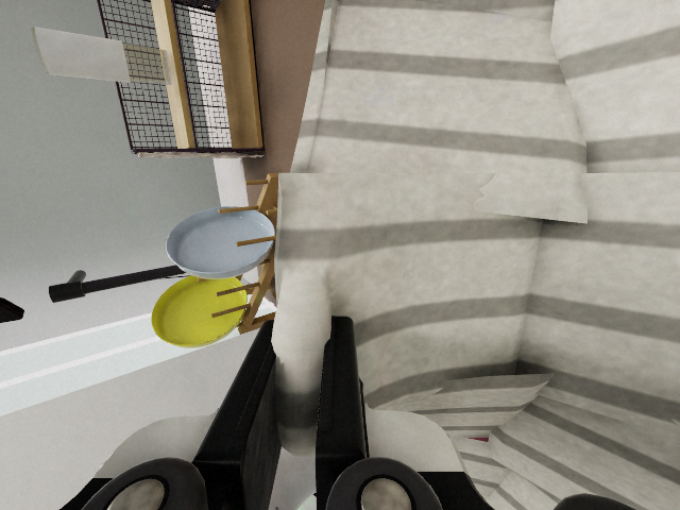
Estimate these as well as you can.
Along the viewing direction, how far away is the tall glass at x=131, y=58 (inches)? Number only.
19.8
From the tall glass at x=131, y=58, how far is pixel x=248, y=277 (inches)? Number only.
23.1
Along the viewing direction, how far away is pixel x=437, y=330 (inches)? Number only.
3.7
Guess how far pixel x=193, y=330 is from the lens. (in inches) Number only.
22.8
